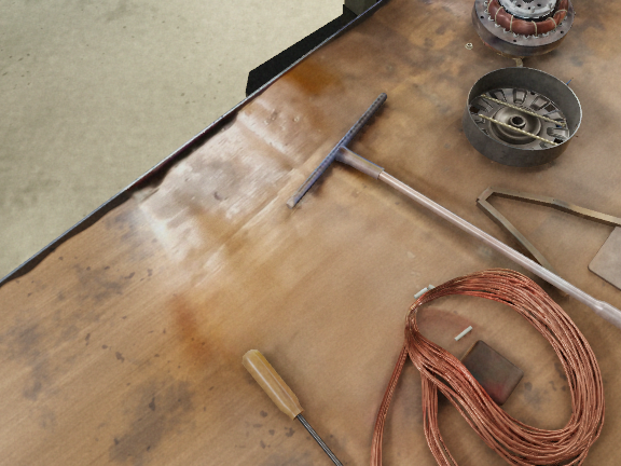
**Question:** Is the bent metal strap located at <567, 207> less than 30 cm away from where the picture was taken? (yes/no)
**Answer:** no

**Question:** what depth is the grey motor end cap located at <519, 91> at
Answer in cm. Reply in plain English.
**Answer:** About 80.9 cm from the camera.

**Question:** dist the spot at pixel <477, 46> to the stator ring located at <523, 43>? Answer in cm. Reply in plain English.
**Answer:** That's roughly 7.8 cm.

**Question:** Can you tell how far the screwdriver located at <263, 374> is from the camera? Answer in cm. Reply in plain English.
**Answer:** 61.5 cm.

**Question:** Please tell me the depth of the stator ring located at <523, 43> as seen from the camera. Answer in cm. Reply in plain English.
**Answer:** About 80.2 cm.

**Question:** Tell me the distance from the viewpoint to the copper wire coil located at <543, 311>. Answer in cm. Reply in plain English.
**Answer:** Roughly 64.4 cm.

